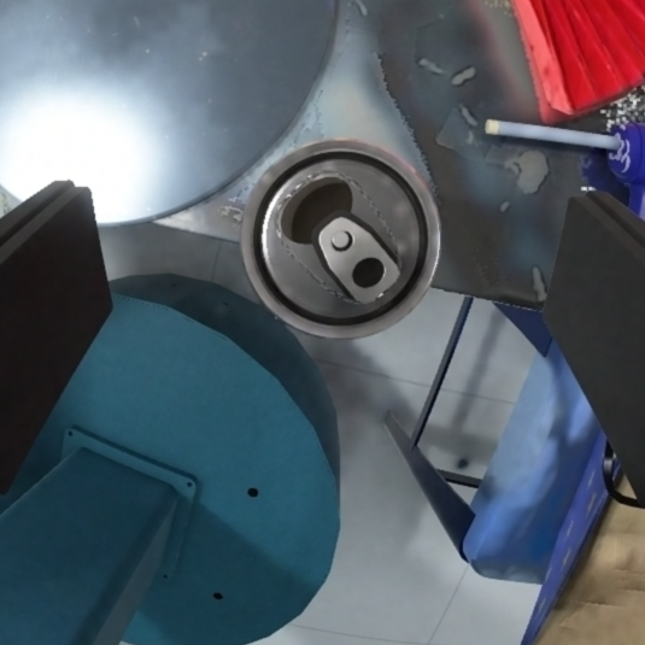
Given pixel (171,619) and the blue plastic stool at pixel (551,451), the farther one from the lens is pixel (171,619).
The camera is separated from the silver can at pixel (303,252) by 13.1 centimeters.
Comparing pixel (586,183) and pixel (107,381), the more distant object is pixel (107,381).
